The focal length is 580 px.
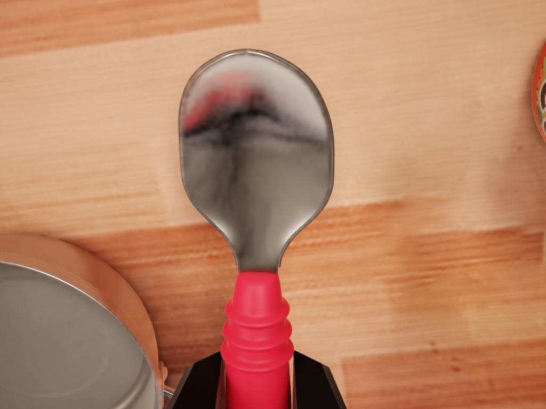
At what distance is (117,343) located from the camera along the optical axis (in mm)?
222

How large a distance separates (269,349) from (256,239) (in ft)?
0.083

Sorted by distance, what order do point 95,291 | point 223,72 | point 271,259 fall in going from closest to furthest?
point 223,72, point 271,259, point 95,291

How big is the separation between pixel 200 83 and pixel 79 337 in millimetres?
142

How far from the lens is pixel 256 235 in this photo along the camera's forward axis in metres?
0.136

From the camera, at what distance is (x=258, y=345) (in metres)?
0.134

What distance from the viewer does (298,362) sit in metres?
0.144

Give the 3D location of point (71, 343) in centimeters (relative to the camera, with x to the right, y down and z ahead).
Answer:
(-7.7, 5.3, 22.3)

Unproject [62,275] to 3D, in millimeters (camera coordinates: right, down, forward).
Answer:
(-64, 21, 176)

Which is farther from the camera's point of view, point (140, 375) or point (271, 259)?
point (140, 375)

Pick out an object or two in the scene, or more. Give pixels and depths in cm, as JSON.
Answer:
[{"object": "spoon", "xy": [265, 190], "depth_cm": 13.4}]

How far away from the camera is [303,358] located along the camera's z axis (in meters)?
0.146

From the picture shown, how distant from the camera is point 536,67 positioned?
17.6cm

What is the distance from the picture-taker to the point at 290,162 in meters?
0.130

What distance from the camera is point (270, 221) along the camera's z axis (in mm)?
135

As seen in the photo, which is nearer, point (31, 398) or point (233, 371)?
point (233, 371)
